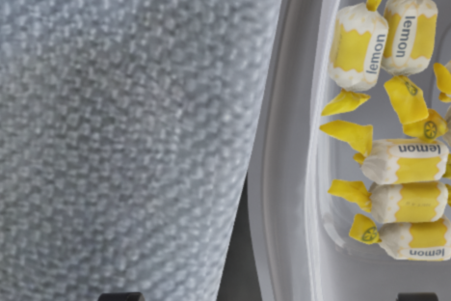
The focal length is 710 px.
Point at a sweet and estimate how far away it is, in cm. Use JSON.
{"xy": [374, 162], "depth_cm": 22.3}
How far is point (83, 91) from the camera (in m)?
0.204
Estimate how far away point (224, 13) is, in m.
0.197
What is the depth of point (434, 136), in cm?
22.2
